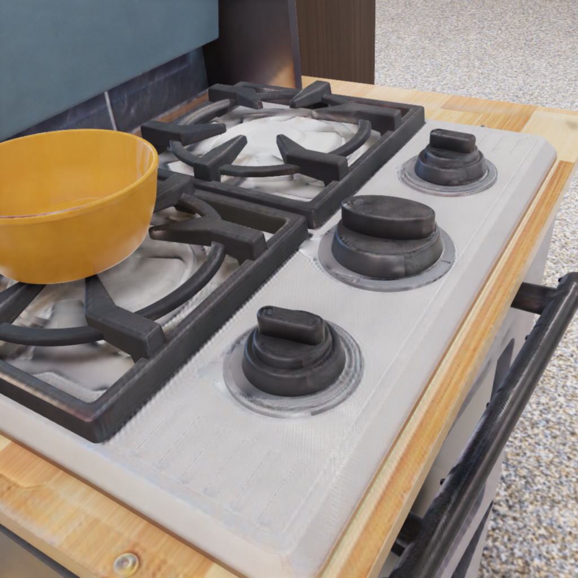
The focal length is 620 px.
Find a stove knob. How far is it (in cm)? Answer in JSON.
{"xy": [444, 160], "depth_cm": 30.3}
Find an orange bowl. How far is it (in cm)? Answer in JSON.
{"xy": [66, 222], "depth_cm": 20.9}
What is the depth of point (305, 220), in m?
0.28
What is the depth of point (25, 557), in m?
0.20
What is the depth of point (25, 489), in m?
0.20
